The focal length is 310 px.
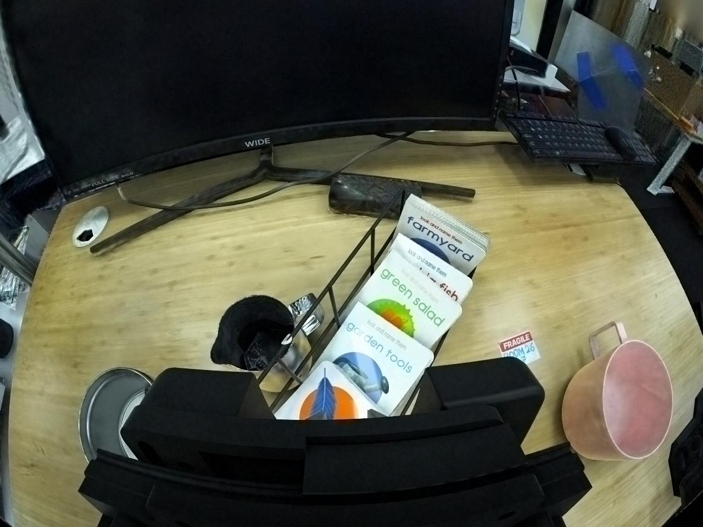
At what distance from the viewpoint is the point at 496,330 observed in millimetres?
323

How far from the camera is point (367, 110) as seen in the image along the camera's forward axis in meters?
0.379

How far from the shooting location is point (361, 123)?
1.279ft

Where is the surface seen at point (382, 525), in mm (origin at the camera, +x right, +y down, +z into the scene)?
(3, 28, 24)

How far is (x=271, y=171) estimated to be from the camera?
17.39 inches

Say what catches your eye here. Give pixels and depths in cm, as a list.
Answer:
- pink cup [628,383]: 24.8 cm
- white book [430,262]: 28.5 cm
- computer mouse [625,145]: 40.4 cm
- black wire rack [290,338]: 20.9 cm
- black keyboard [531,127]: 42.8 cm

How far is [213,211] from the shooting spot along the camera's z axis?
419 mm

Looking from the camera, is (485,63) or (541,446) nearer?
(541,446)

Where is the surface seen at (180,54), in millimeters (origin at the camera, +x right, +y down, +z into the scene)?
(-208, -254, 273)

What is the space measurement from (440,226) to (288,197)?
243 mm

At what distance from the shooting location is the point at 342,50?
1.031 feet

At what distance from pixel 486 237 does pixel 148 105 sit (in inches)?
17.18

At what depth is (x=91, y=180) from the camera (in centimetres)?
35.2

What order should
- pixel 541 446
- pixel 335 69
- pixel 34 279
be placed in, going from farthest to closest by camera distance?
pixel 34 279 → pixel 335 69 → pixel 541 446

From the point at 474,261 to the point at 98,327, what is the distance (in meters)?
0.476

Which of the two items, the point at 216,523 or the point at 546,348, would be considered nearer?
the point at 216,523

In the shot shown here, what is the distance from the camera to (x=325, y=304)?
34.3 centimetres

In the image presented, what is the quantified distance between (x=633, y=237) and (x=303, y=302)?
1.920 ft
